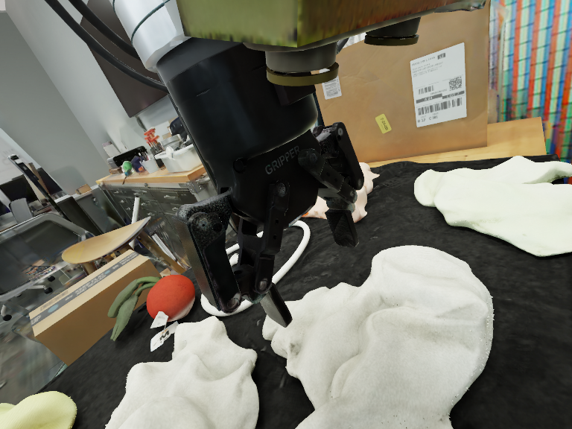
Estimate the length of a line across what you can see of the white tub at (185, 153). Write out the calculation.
Physical span ≈ 18.2 cm
Edges: (167, 138), (183, 171)
Apparent span = sqrt((183 - 167)^2 + (171 - 138)^2) = 37 px
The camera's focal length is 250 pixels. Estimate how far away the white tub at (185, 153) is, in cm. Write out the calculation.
Depth = focal length * physical span / apparent span = 250 * 18.2 / 37 = 123.0 cm
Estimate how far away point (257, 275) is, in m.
0.147
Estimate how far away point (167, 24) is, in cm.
9.9
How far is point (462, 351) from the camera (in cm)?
22.3
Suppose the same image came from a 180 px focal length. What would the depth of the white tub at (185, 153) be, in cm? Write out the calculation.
Depth = focal length * physical span / apparent span = 180 * 18.2 / 37 = 88.5 cm
